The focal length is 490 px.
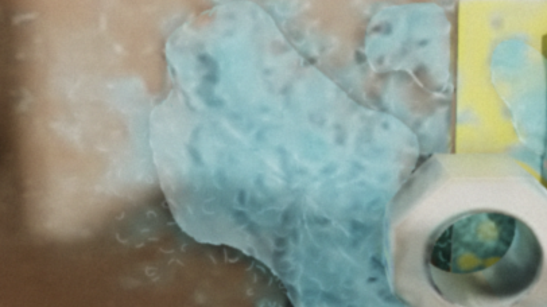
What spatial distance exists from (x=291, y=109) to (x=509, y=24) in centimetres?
7.6

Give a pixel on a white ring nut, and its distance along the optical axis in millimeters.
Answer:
(543, 280), 154 millimeters

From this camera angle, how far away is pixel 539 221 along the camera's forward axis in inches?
5.85

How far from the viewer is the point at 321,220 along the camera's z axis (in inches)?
6.70

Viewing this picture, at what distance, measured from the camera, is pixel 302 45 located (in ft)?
0.534

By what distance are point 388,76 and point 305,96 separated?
0.030 metres

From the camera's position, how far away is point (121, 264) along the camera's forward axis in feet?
0.621

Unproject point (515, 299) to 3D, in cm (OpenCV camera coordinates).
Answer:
(7.7, 4.6, 15.8)

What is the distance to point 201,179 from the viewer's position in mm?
169

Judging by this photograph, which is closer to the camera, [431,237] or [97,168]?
[431,237]

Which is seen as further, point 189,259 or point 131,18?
point 189,259

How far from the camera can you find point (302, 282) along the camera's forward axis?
179 mm

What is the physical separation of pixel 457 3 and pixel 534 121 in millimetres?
47

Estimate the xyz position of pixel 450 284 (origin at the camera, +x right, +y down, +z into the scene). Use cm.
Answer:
(6.2, 4.5, 17.3)

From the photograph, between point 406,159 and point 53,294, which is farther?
point 53,294

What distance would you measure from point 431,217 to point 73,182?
0.126 metres

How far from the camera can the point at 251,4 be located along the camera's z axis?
6.14 inches

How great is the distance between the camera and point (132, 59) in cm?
16.6
